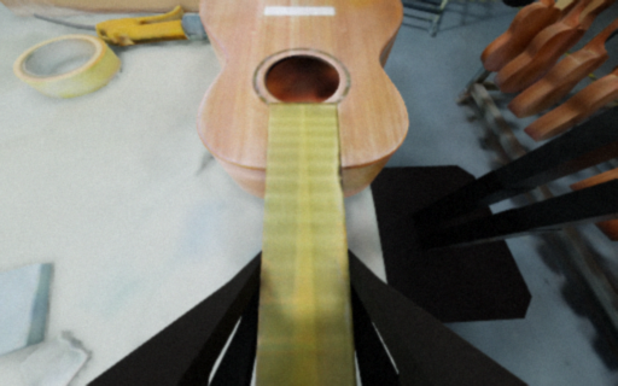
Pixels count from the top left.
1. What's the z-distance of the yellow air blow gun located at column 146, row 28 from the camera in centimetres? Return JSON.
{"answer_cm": 25}
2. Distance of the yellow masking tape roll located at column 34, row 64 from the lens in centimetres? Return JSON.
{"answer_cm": 22}
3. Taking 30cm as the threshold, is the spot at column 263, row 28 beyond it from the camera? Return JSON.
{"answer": false}
